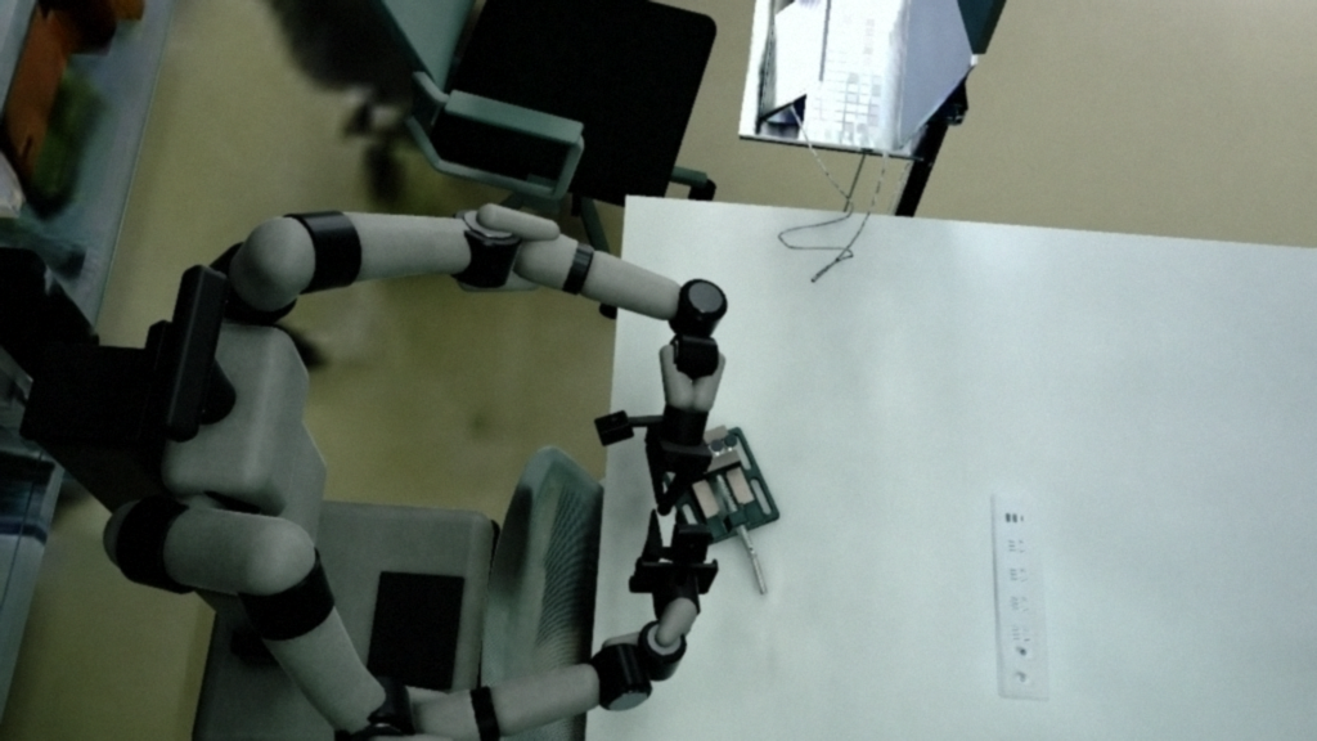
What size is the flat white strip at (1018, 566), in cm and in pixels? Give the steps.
Physical size: about 29.2 cm
Opposite edges: (1016, 495), (1023, 699)
Size in pixels = sqrt((1023 - 1016)^2 + (699 - 495)^2) = 204 px
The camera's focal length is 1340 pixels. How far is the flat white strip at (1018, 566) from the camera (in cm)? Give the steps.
Depth = focal length * physical size / size in pixels = 1340 * 29.2 / 204 = 191.8 cm
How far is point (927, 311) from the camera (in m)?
2.063
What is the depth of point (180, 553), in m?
1.353
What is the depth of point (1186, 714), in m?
1.827
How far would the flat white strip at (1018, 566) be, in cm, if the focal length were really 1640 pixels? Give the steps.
Depth = focal length * physical size / size in pixels = 1640 * 29.2 / 204 = 234.7 cm
